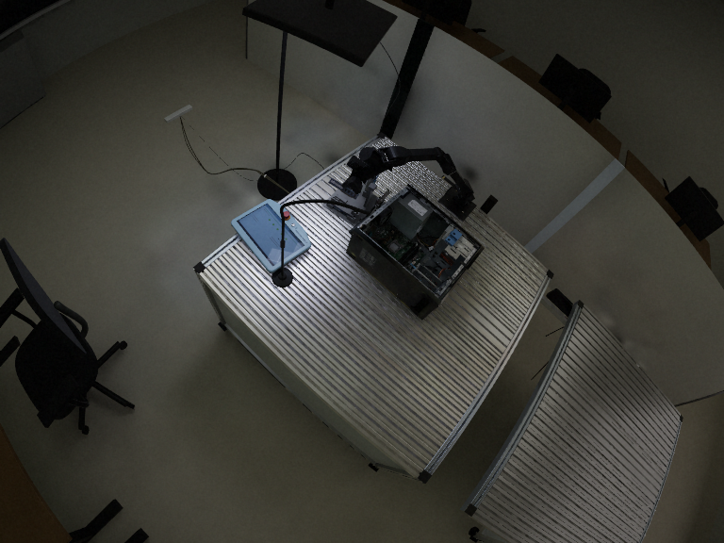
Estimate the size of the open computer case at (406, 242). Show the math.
Actual size ≈ 41.6 cm
Endpoints: (373, 213), (455, 285)
Size in the image = sqrt((455 - 373)^2 + (285 - 213)^2) = 109 px
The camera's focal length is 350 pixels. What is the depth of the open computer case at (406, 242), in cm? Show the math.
Distance = focal length * actual size / size in the image = 350 * 41.6 / 109 = 133.6 cm
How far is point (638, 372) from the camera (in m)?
1.50
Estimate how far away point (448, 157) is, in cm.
135.6
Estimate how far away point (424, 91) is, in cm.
225.0
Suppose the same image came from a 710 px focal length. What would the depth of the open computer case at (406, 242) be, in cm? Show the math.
Distance = focal length * actual size / size in the image = 710 * 41.6 / 109 = 271.0 cm
